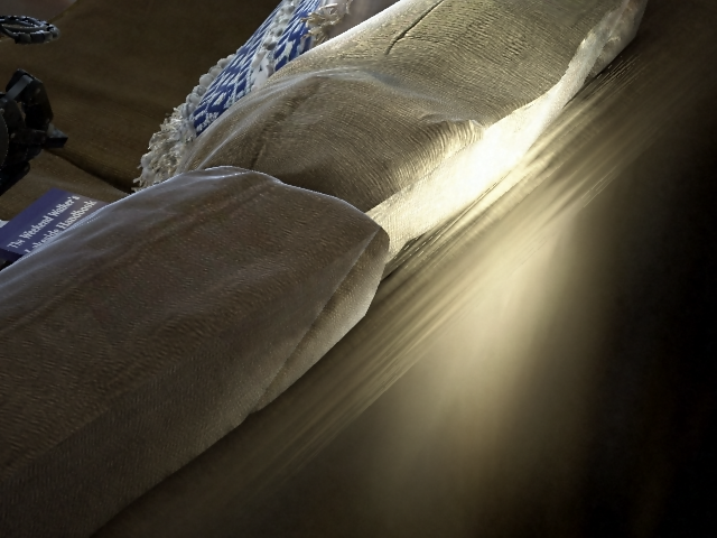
Comparing the point at (46, 364) with the point at (623, 312), the object at greater depth is the point at (623, 312).
The camera is separated from the point at (649, 370) by two hundred twenty-one centimetres.
Looking through the camera, the point at (250, 260) is about one hundred fifty-eight centimetres away.
